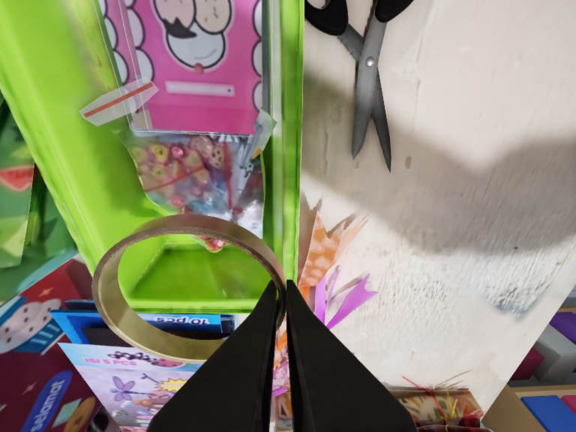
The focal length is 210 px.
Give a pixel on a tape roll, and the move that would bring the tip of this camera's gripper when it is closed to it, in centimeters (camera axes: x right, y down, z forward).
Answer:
[197,224], offset (-3.3, -3.5, -2.9)

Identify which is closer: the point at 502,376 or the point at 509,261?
the point at 509,261

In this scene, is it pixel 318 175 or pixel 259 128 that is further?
pixel 318 175

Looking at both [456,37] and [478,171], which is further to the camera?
[478,171]

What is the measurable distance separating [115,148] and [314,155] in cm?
15.1

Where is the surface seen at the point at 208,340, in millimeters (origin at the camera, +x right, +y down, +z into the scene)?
(-48, 75, 129)

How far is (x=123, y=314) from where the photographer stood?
109 mm

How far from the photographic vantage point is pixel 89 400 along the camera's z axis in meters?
0.223

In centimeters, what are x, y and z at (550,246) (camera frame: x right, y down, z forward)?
(28.1, 3.2, 22.7)

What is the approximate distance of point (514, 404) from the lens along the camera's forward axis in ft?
2.994

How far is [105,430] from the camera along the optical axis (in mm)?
235

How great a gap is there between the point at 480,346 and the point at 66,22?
525 millimetres

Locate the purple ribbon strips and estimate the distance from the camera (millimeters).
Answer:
[357,299], 233 millimeters

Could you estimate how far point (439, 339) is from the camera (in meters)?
0.291

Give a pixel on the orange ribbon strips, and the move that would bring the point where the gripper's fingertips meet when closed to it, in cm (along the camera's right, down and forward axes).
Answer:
[325,255], offset (3.6, -0.4, 7.3)

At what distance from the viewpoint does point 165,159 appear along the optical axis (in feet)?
0.514

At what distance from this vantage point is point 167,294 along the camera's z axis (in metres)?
0.172

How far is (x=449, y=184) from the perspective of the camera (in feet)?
0.641

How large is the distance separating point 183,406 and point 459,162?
0.785ft

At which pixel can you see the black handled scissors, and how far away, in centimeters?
(368, 78), 15.4 centimeters

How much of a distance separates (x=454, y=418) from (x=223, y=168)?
18.54 inches
